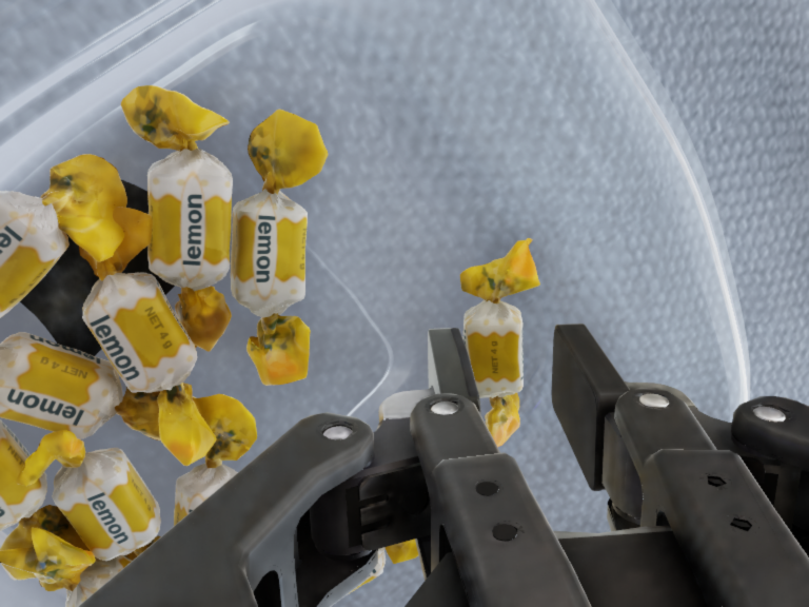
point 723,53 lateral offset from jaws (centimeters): right: 6.4
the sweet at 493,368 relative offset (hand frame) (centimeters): left: 0.1, down: 0.4, forward: 0.6
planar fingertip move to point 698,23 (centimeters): right: 5.5, up: 7.6
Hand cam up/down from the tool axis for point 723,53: up
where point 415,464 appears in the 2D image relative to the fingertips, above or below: below
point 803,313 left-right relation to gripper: right
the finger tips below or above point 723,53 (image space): below
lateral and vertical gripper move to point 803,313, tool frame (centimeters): right: 11.4, down: 1.5
